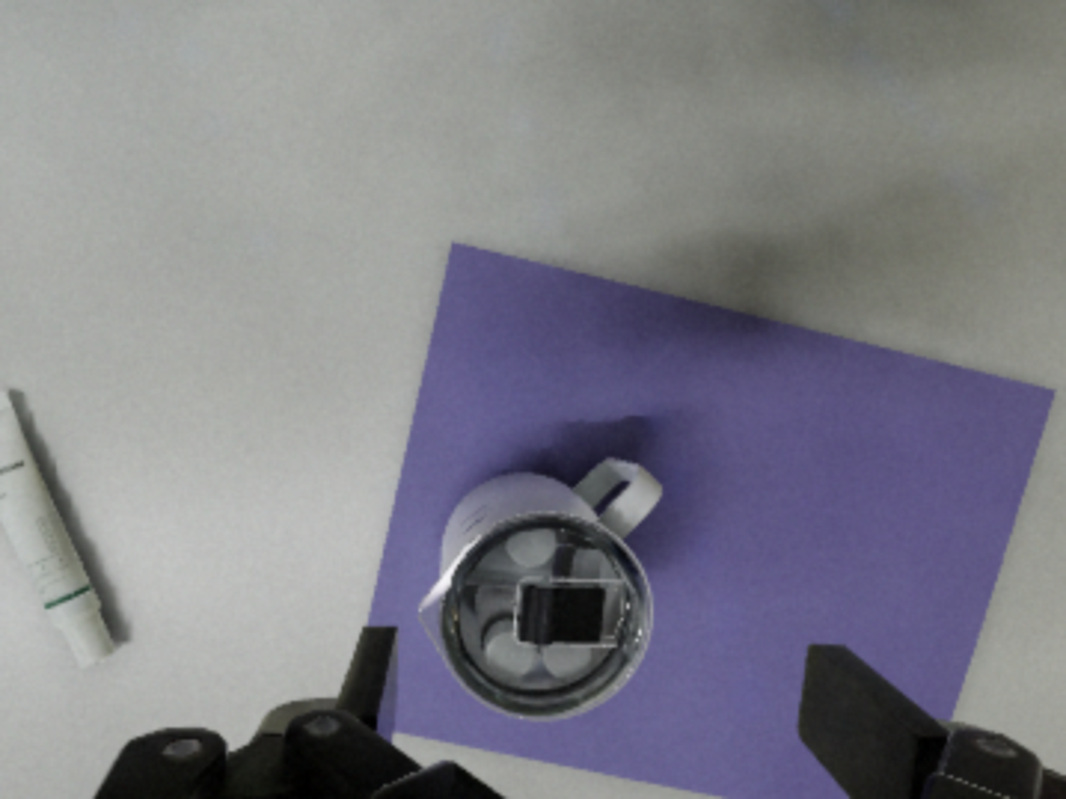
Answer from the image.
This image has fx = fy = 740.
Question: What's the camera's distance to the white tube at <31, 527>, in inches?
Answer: 14.3 inches

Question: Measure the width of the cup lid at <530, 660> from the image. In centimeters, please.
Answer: 8.6 centimeters

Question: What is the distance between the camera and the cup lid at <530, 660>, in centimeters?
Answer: 30.1 centimeters

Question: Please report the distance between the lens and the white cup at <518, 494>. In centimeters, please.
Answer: 32.7 centimeters

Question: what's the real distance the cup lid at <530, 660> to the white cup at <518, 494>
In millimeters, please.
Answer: 72 millimeters

